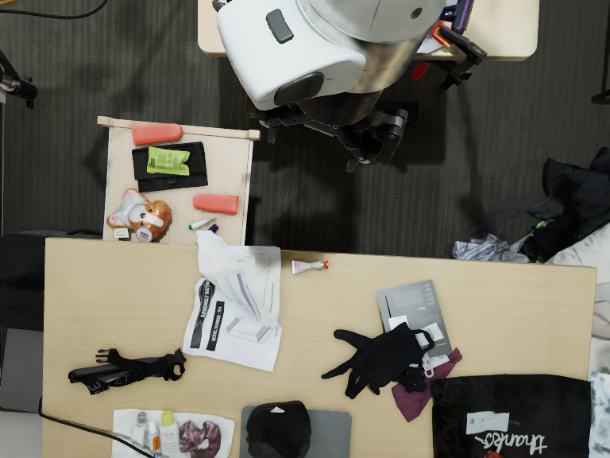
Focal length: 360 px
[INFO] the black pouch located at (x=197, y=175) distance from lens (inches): 34
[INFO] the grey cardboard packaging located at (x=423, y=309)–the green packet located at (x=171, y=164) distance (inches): 26
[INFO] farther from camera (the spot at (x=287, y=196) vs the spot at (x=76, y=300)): spot at (x=287, y=196)
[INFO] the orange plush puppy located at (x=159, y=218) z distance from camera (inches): 33
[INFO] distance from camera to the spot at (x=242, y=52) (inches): 8
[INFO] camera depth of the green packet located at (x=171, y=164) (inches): 33
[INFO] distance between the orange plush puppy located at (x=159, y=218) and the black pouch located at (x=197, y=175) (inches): 5
